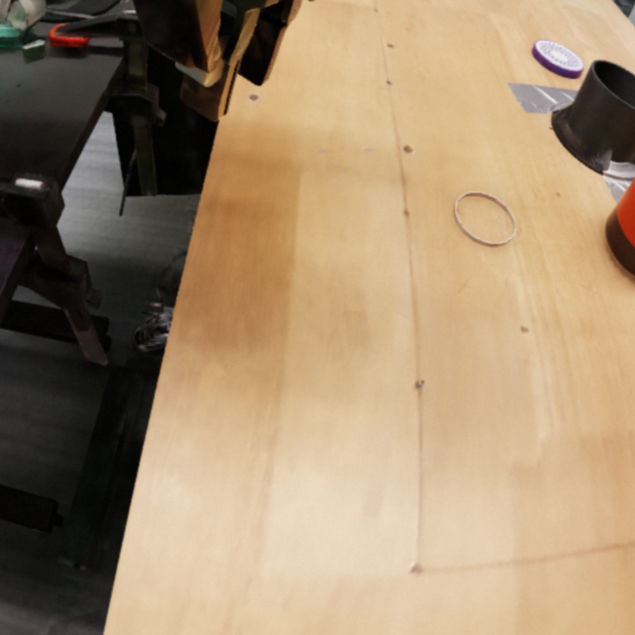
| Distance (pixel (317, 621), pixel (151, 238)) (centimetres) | 126.5 |
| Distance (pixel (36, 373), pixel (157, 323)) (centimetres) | 31.4 |
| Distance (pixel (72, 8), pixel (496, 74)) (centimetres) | 46.8 |
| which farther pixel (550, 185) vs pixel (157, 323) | pixel (157, 323) |
